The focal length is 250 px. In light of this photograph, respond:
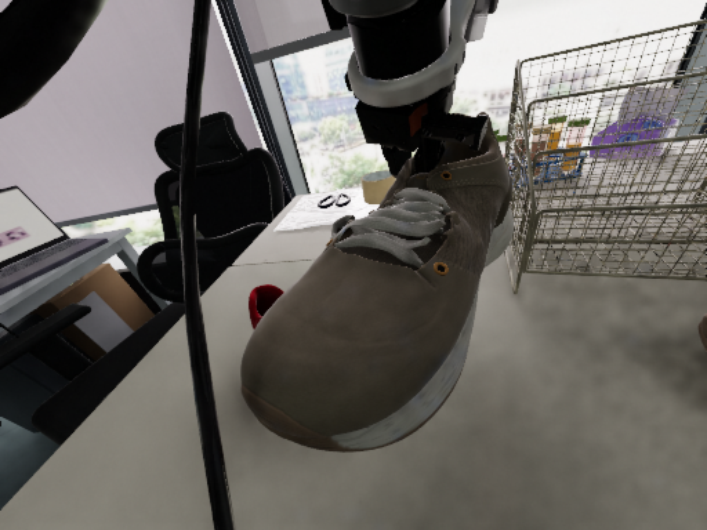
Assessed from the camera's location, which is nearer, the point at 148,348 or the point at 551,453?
the point at 551,453

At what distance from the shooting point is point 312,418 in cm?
7.7

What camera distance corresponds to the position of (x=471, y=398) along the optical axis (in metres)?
0.225

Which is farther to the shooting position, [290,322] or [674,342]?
[674,342]

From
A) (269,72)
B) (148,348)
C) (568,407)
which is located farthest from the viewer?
(269,72)

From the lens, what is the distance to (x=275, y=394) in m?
0.079

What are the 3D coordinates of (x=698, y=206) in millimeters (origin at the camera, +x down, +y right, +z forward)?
(-47, 274, 202)

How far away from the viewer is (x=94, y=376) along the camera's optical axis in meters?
0.753

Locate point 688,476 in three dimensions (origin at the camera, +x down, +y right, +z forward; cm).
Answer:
(13.6, 21.4, 16.3)

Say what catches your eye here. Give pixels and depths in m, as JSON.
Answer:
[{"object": "wire basket", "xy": [530, 240], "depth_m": 0.262}, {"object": "large grey brown shoe", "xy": [380, 308], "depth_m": 0.098}]

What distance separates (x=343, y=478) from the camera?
0.641ft

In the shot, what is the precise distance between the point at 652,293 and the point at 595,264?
6.2cm

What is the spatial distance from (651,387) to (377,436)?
0.867 ft

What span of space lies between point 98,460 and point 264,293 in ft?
0.700

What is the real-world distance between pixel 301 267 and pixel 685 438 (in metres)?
0.449

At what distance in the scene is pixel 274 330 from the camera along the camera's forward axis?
3.76 inches

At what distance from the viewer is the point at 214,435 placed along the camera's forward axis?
0.068 m

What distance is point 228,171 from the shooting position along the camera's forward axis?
0.907 m
